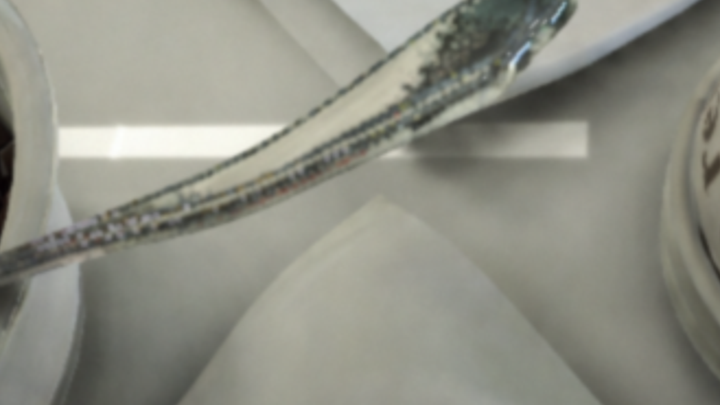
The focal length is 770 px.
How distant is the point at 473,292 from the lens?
0.401ft

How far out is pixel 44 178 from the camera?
12.8cm

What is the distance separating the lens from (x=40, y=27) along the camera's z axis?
234 millimetres

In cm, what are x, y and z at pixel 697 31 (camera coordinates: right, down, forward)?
(7.9, -4.0, 17.3)

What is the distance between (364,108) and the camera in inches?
2.77

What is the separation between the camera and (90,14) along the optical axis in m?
0.23

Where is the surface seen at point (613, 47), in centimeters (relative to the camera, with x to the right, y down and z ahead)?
(5.5, -3.4, 16.2)

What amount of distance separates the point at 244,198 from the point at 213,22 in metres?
0.15

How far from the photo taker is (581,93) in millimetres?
174

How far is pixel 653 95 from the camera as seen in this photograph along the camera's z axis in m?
0.17

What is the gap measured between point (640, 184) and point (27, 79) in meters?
0.12

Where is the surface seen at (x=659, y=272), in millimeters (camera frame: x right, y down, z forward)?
(60, 14, 149)

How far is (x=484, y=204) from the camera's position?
0.17 m

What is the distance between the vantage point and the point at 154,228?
3.47 inches
